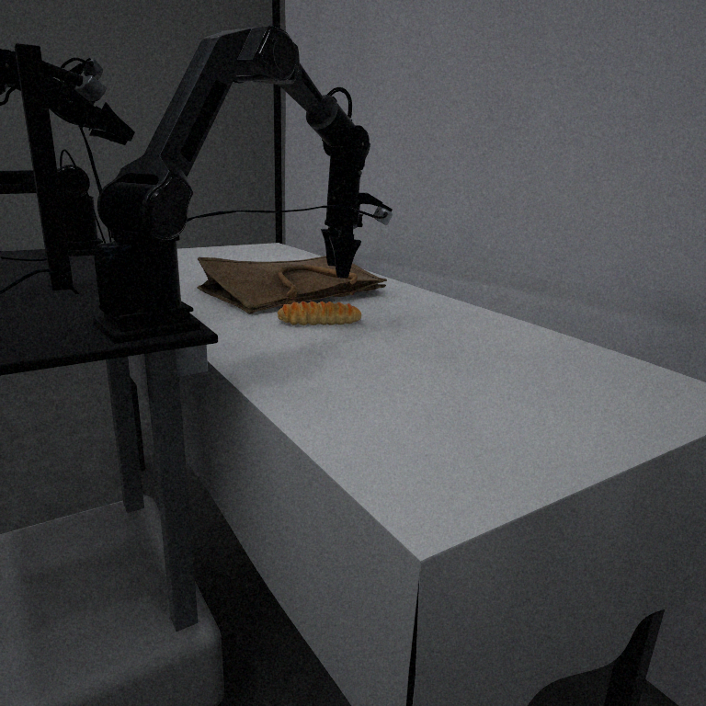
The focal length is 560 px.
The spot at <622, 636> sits 27 inches from the camera.
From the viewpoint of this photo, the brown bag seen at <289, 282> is 48 inches away.
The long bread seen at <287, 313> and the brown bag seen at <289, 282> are 7 inches apart.
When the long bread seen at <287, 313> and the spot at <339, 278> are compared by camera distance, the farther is the spot at <339, 278>.
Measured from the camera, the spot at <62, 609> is 41 inches away.
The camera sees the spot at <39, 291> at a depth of 34 inches.
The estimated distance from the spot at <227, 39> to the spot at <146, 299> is 14 inches.
